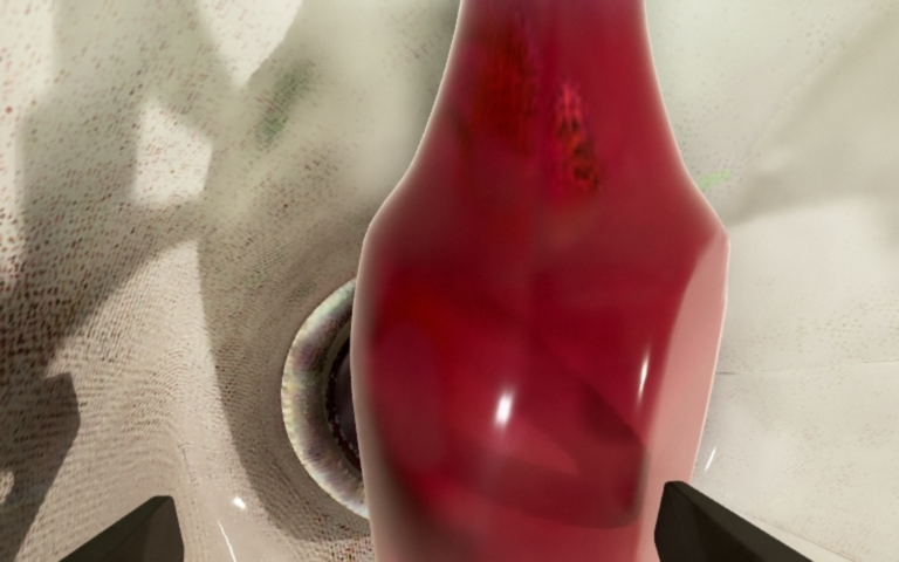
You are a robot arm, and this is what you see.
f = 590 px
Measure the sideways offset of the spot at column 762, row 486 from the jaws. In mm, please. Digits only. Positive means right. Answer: 106
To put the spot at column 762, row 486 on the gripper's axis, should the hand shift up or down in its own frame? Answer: down
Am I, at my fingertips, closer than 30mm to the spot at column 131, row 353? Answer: no
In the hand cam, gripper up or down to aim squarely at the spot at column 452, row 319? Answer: up
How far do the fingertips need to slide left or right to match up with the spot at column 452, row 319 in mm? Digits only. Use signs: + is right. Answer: 5
